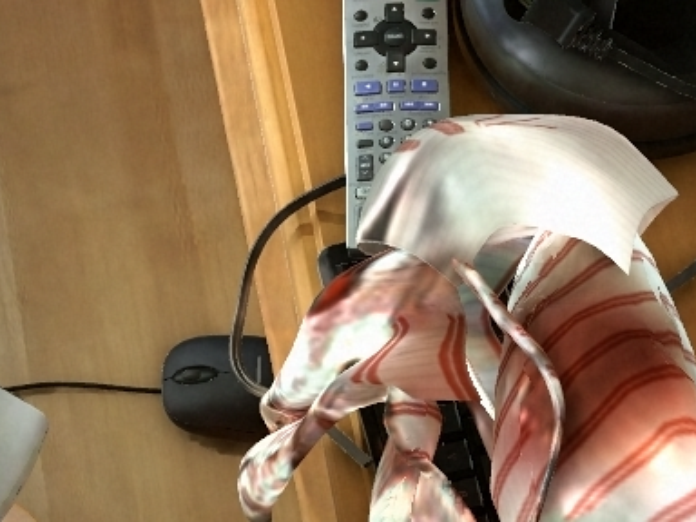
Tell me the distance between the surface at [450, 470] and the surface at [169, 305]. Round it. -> 0.6 m
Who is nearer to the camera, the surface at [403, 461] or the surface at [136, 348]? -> the surface at [403, 461]
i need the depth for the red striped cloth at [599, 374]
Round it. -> 1.4 m
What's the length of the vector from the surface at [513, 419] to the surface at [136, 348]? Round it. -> 0.6 m
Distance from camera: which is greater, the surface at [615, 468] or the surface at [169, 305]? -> the surface at [169, 305]
